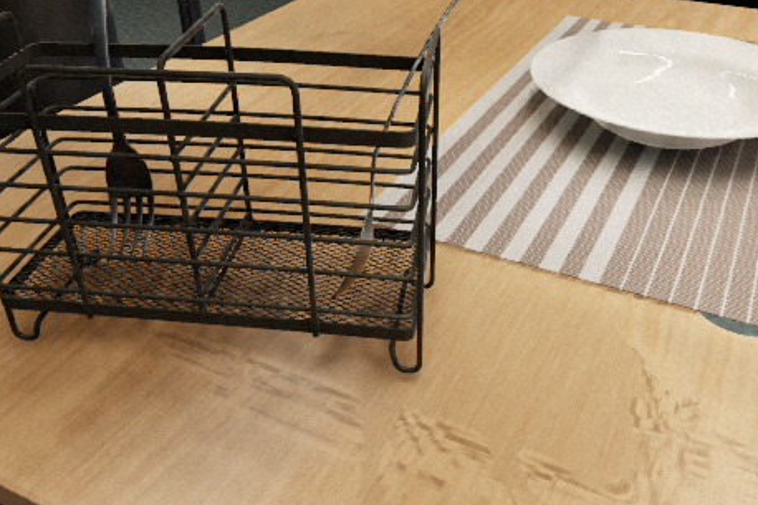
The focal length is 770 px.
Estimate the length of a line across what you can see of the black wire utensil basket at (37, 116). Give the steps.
Real span ≈ 13.0 cm
Opposite edges: (166, 320), (190, 28)
Span in pixels = √((190 - 166)² + (320 - 28)²) = 293 px
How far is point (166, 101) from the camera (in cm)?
29.3
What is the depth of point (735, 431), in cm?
33.0
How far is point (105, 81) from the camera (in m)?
0.367
